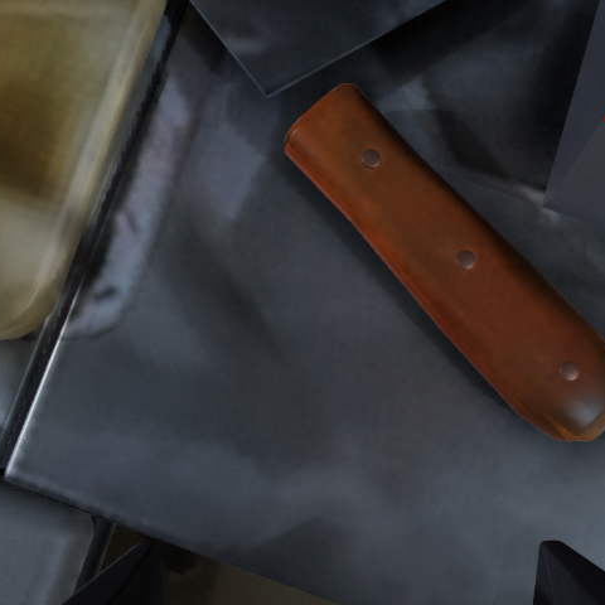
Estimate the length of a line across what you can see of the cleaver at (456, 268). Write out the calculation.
True size ≈ 3.0 cm
Opposite edges: (420, 304), (497, 230)
Size in pixels = √((497 − 420)² + (304 − 230)²) = 107 px
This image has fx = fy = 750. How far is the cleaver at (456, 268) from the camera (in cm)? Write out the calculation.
Distance from the camera = focal length × true size / size in pixels = 750 × 3.0 / 107 = 21.0 cm
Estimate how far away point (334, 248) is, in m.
0.23
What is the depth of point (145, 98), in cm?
23.8
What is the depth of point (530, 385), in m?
0.20
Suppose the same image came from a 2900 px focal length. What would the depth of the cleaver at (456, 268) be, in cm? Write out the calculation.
Distance from the camera = focal length × true size / size in pixels = 2900 × 3.0 / 107 = 81.3 cm
